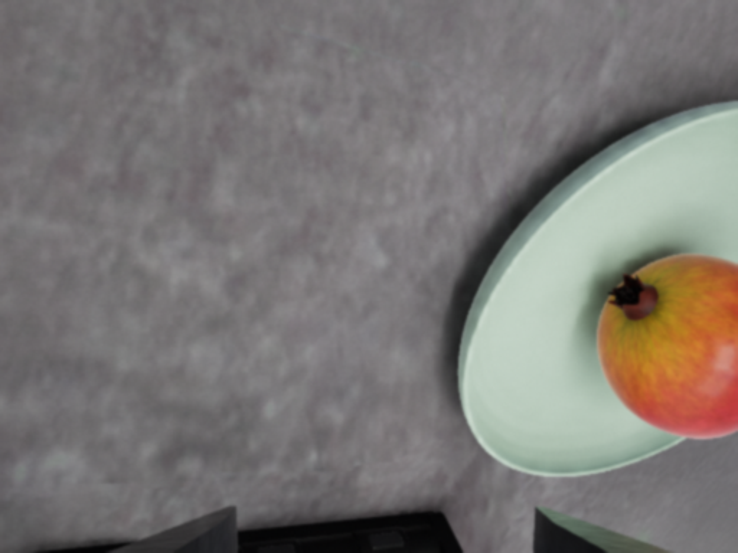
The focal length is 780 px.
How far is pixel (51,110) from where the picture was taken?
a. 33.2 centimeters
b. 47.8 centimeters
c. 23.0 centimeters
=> c.
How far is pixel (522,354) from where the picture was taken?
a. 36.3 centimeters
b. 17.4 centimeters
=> a.
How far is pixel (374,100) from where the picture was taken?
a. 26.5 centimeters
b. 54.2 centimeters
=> a.
